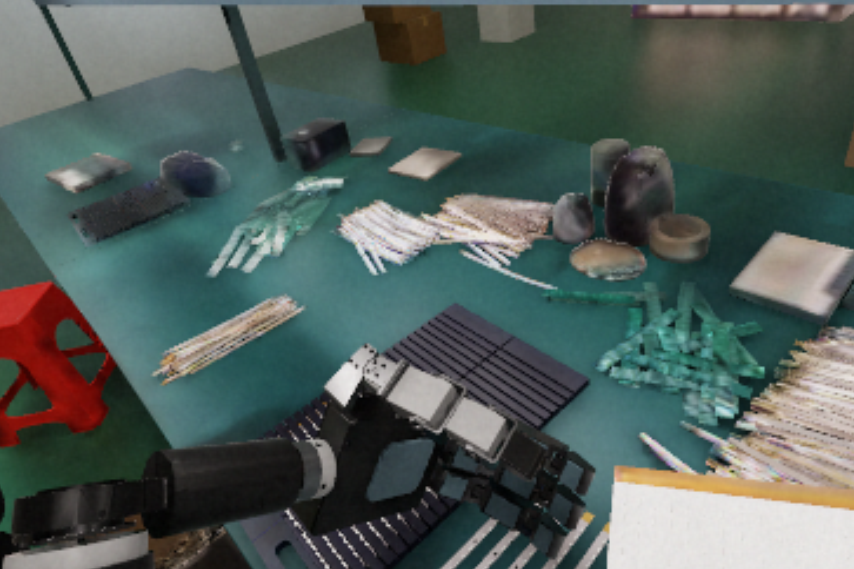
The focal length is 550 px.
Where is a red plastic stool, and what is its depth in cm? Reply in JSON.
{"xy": [22, 330], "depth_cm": 176.7}
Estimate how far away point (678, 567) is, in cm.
32.9
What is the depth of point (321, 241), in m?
1.262
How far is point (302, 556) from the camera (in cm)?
63.0
